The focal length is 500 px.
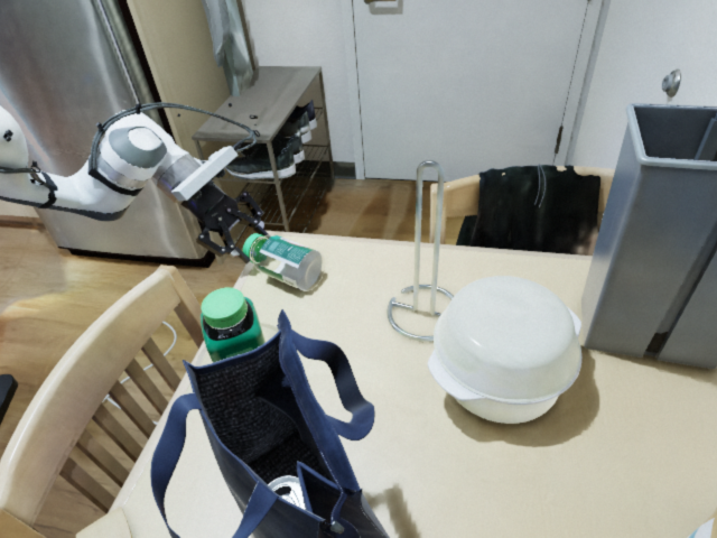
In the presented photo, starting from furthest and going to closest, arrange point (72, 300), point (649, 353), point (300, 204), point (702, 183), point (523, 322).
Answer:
point (300, 204)
point (72, 300)
point (649, 353)
point (523, 322)
point (702, 183)

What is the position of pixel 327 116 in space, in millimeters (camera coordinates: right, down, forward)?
(-156, -770, 2502)

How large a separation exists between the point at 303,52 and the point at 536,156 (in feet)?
3.970

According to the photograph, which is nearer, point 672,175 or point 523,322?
point 672,175

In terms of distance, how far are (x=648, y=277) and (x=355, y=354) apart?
0.447 meters

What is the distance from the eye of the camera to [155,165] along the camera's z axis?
2.807ft

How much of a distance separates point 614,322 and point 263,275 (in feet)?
2.064

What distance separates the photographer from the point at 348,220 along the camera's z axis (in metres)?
2.431

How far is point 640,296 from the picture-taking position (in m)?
0.706

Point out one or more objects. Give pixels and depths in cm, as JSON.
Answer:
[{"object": "white round container", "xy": [519, 356], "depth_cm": 63.9}, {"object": "metal paper towel holder", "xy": [437, 168], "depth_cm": 67.8}, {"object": "wooden chair", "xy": [21, 489], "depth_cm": 61.9}, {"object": "navy blue bag", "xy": [270, 388], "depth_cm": 59.3}, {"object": "jar", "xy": [298, 268], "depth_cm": 90.3}]

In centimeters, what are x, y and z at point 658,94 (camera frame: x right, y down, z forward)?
(80.1, -46.6, 134.2)

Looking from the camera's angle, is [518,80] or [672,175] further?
[518,80]

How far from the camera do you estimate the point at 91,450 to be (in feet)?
2.472

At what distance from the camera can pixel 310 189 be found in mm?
2658

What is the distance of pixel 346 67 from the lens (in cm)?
230.5

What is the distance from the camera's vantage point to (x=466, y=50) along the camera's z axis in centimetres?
215.0

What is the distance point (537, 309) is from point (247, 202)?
1.944 ft

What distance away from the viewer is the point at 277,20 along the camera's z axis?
2.239 m
